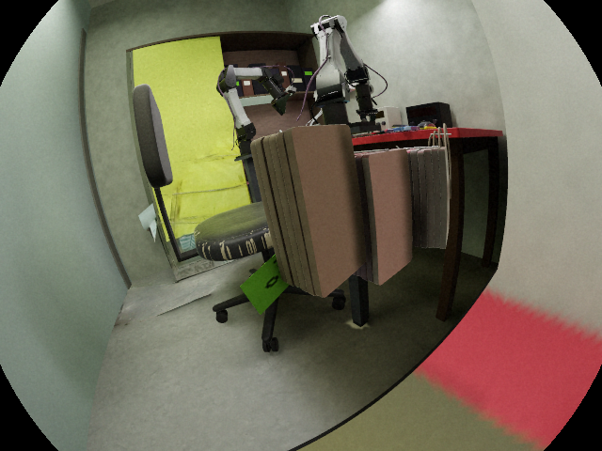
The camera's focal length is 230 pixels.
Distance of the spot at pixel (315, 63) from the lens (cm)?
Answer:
143 centimeters
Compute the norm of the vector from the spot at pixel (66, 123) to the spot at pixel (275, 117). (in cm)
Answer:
148 centimeters
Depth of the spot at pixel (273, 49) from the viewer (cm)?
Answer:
146 centimeters
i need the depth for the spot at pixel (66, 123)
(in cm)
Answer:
70 centimeters
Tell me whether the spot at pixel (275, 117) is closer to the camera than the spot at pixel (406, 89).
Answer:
No
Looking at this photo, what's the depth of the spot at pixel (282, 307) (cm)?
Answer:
90 centimeters
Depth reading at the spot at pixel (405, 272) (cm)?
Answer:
94 centimeters
